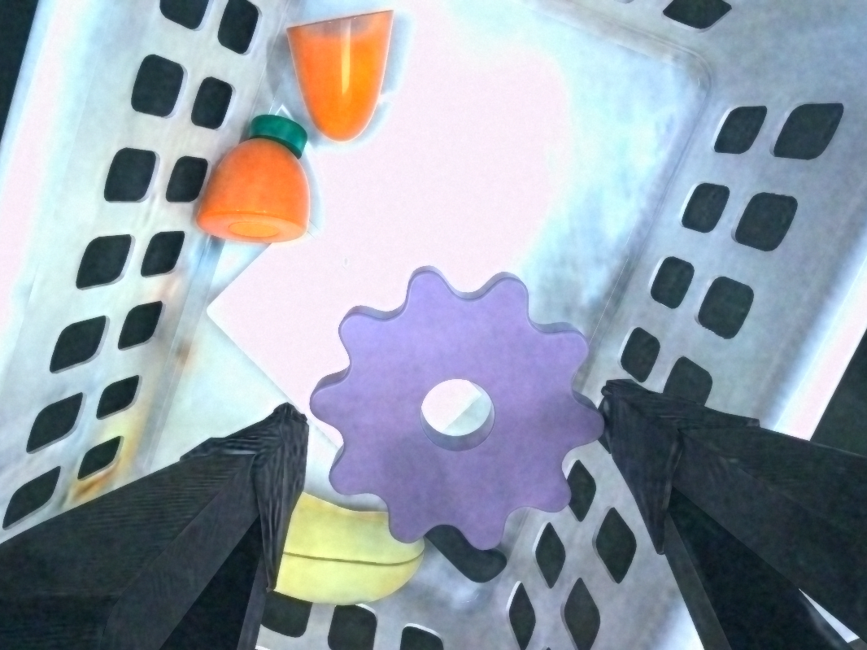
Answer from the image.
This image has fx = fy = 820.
How far does the toy carrot stump at column 267, row 202 sit from the gripper fingertips? Answer in a sentence.
The Euclidean distance from the gripper fingertips to the toy carrot stump at column 267, row 202 is 13.0 centimeters.
